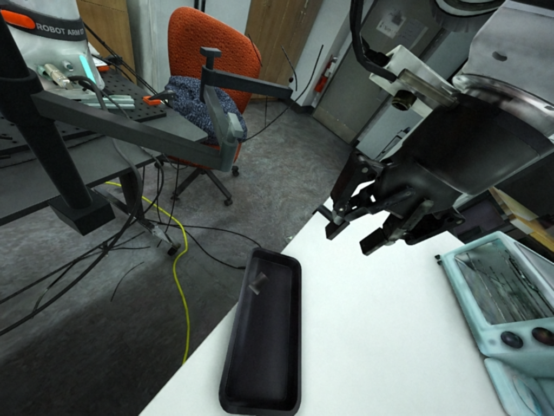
(1) Camera distance of the spot at 92,64, in mm?
Solution: 457mm
(2) How far is the spot at 400,200 from the black tray located at 263,334, in mm?
Solution: 298mm
(3) I need to know which is nearer the camera, the spot at 400,200 or the black tray located at 263,334.
Solution: the spot at 400,200
(4) Please report the distance between the lens and the spot at 548,303. Measure in mm.
Solution: 557mm
(5) Is it more than 900mm from the camera to the spot at 518,323? Write 1 for yes and 0 for no.
Solution: 0
(6) Out of the spot at 96,150 and the spot at 504,48, which one is the farther away?
Solution: the spot at 96,150
(7) Next, the distance between the spot at 548,303 and the spot at 504,48. Measure in mm.
Solution: 939mm
(8) Could you estimate how far the spot at 140,259 is from the camera, in mm?
Solution: 986mm
